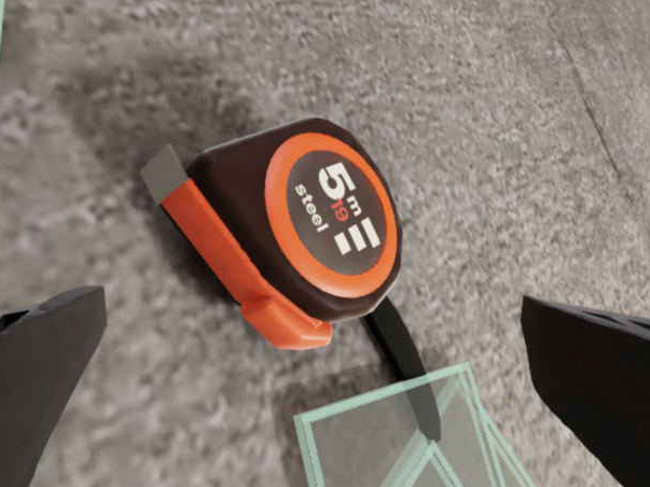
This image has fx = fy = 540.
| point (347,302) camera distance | 15.3 cm. |
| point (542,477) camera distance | 25.1 cm. |
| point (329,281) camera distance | 14.8 cm. |
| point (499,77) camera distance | 34.3 cm. |
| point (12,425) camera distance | 6.7 cm. |
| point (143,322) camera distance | 14.9 cm. |
